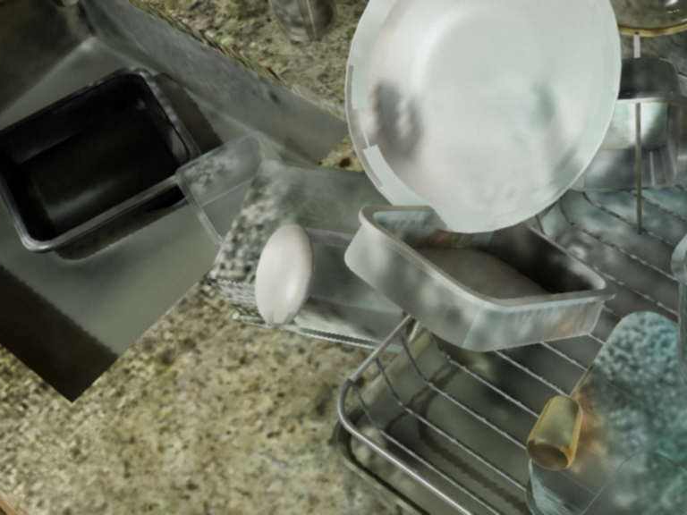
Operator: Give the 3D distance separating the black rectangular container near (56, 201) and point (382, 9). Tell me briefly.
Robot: About 0.59 m.
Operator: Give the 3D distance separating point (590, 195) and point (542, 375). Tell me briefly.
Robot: About 0.18 m.
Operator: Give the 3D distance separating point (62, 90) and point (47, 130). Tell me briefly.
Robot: About 0.09 m.
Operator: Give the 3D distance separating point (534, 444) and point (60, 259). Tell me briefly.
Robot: About 0.70 m.
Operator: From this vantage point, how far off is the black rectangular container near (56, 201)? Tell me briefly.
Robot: Around 1.40 m.
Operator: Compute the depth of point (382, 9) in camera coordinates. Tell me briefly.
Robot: Looks like 0.93 m.
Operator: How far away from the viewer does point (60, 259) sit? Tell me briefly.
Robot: Maybe 1.35 m.
